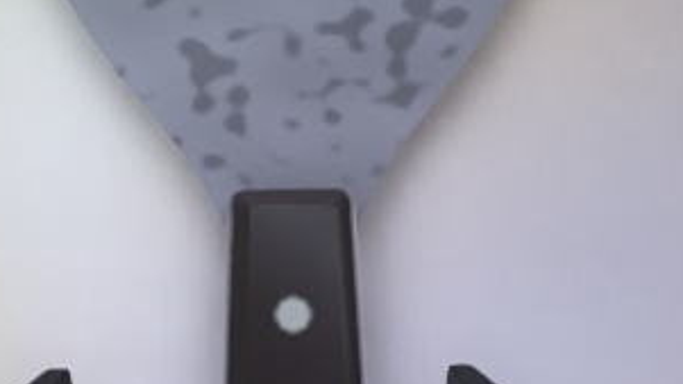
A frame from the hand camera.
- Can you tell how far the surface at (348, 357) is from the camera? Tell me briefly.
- 0.144 m or so.
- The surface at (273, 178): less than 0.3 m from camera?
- yes
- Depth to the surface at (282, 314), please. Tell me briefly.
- Estimated at 0.144 m.
